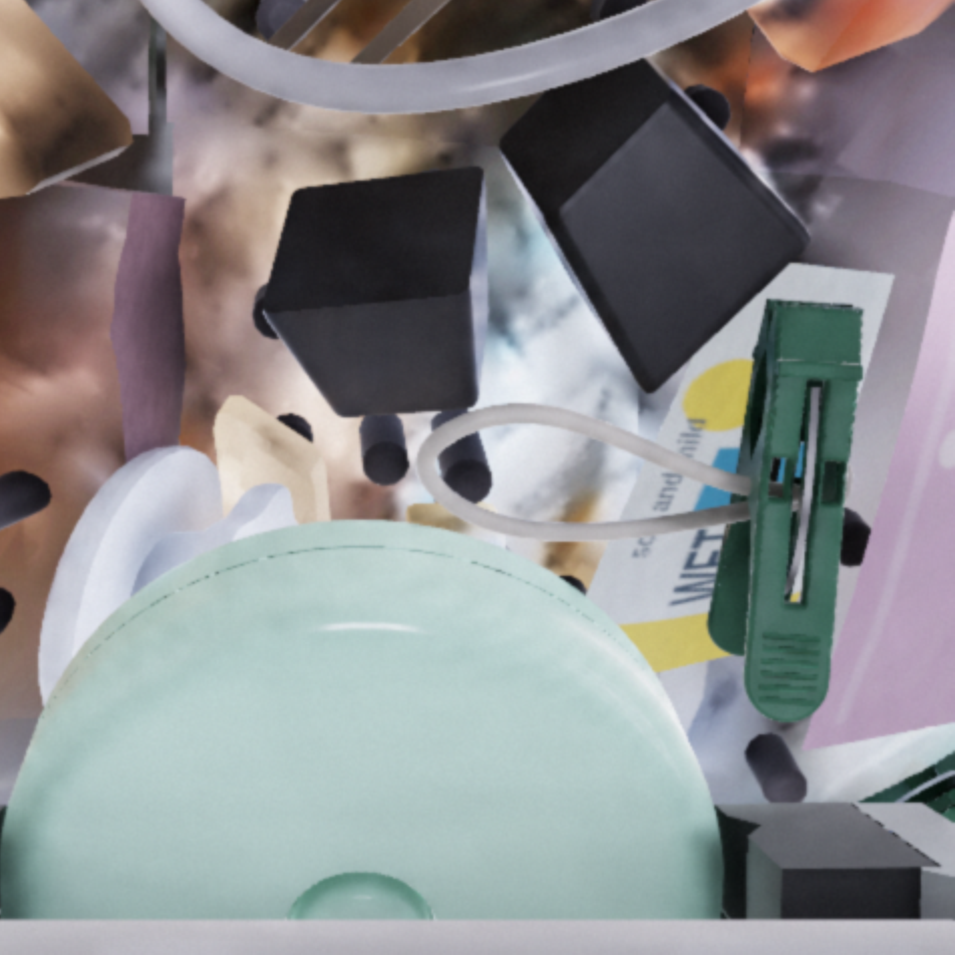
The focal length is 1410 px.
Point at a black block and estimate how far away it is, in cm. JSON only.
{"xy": [342, 269], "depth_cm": 17.5}
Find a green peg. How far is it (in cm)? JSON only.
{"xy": [765, 534], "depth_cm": 17.8}
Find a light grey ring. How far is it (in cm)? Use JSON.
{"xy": [626, 41], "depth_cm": 14.6}
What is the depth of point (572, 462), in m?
0.217
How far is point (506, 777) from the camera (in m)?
0.090
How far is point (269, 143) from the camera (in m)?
0.201
